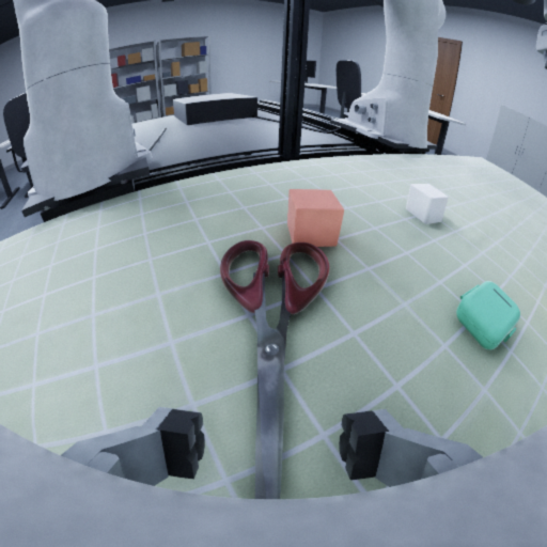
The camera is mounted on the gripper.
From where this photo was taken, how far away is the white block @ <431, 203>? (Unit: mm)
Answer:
It's roughly 225 mm from the lens.
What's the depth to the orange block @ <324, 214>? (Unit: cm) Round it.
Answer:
Estimated at 18 cm.
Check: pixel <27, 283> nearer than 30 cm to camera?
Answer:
Yep.
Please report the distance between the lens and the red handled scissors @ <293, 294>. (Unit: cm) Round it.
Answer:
Maybe 15 cm.
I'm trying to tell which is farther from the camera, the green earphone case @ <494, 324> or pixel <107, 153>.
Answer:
Pixel <107, 153> lies farther out.
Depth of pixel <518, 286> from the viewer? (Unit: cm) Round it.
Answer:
About 18 cm from the camera.
